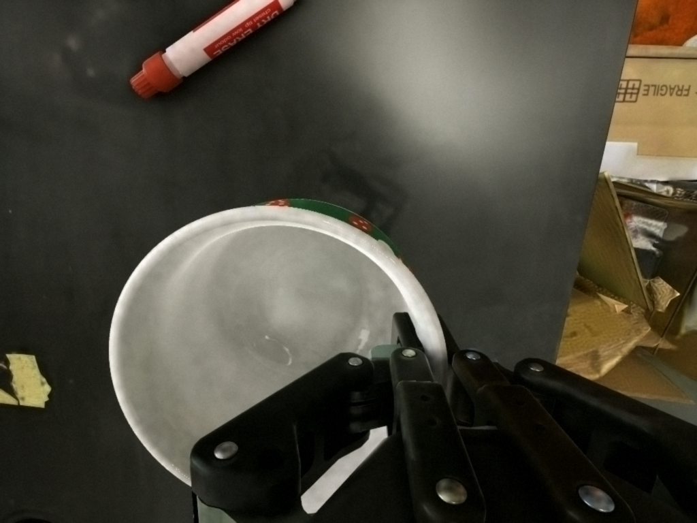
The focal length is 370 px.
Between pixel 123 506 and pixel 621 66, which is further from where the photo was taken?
pixel 123 506

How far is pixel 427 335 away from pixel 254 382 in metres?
0.117

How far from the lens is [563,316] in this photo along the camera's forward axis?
274mm

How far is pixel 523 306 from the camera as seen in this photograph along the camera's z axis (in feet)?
0.897

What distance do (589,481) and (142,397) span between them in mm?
142

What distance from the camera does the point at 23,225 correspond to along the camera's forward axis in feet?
0.899

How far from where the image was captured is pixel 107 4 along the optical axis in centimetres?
23.5

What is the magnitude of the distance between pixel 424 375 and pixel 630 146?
2.747ft

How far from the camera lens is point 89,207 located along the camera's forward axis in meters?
0.269

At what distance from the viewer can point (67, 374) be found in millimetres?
304

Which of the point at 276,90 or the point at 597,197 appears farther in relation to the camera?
the point at 597,197

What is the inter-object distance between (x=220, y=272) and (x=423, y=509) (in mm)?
160

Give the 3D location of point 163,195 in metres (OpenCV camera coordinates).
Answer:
(-0.131, -0.047, 0.264)

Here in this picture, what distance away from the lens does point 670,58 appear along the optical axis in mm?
674

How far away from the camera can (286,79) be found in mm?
242

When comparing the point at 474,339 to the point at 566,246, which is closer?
the point at 566,246

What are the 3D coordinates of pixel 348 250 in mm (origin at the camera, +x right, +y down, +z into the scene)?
(0, -6, 201)
